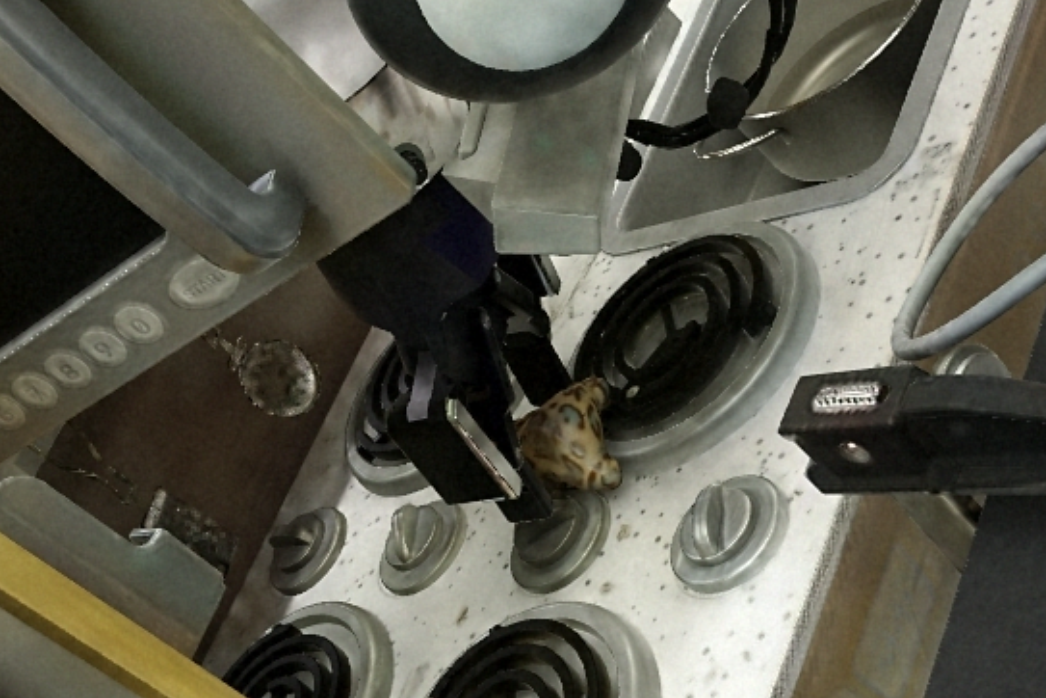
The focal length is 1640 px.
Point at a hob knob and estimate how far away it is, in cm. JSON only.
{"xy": [704, 535], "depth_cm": 63.2}
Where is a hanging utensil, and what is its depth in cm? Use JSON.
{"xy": [278, 371], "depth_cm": 85.9}
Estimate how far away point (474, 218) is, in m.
0.612
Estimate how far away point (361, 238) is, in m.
0.598
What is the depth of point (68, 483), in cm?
84.3
